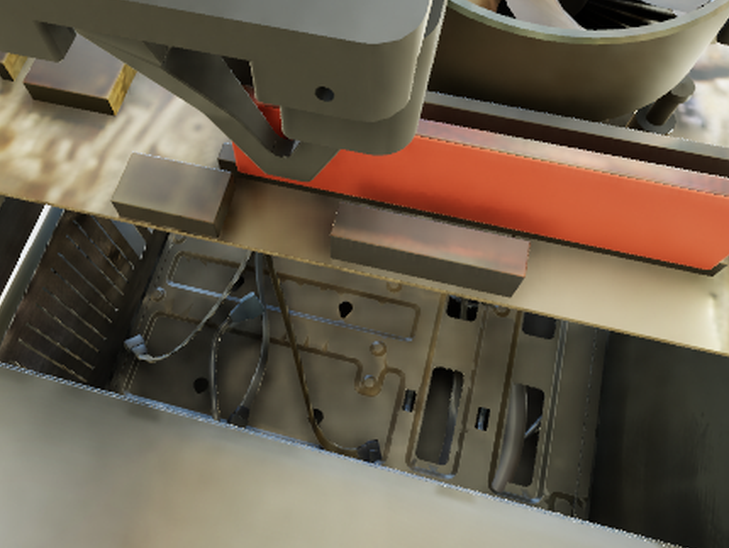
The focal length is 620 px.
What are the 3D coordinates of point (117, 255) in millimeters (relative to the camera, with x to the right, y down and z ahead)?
(-154, -12, 380)

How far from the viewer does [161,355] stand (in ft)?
1.333

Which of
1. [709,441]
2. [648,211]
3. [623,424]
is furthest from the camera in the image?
[623,424]

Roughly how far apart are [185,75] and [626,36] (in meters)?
0.099

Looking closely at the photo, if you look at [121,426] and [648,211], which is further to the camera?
[121,426]

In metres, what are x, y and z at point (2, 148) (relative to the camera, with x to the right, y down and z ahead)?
(-0.114, -0.040, 0.191)

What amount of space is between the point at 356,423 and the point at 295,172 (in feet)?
0.820

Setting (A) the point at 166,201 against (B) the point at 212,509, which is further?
(B) the point at 212,509

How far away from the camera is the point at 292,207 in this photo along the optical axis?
0.614 feet

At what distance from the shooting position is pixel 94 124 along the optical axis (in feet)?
0.644

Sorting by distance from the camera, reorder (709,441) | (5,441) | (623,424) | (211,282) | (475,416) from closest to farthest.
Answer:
(5,441) < (709,441) < (623,424) < (475,416) < (211,282)

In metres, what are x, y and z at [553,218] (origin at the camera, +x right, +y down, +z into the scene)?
(0.051, -0.015, 0.175)

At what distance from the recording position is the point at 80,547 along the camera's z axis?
0.633 feet

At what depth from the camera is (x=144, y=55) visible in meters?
0.118

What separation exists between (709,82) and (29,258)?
16.73 inches

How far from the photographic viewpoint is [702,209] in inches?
6.26

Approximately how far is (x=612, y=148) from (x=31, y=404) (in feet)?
0.664

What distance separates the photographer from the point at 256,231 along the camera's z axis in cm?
18.3

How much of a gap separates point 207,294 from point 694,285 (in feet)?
1.024

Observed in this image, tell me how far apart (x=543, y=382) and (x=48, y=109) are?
1.053ft

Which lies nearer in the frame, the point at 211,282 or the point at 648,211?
the point at 648,211

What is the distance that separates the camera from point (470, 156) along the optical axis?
159 mm

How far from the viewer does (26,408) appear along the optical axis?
211 millimetres
